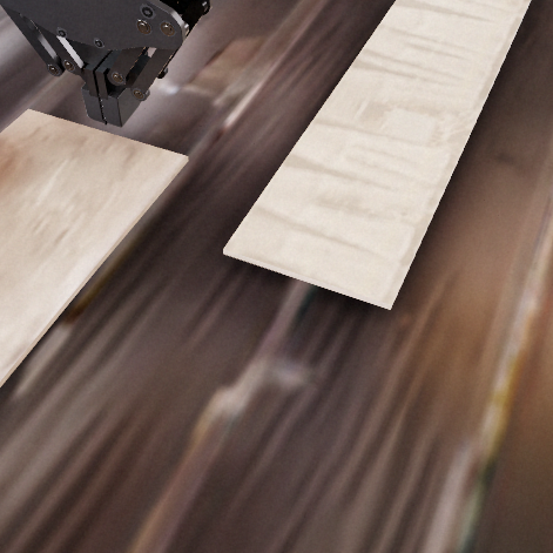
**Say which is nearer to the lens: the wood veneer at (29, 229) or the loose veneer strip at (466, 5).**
wood veneer

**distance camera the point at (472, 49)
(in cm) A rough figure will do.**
44

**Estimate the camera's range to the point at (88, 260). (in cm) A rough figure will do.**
32

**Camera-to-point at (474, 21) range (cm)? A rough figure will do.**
46

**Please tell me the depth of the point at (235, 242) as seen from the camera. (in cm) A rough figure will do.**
33

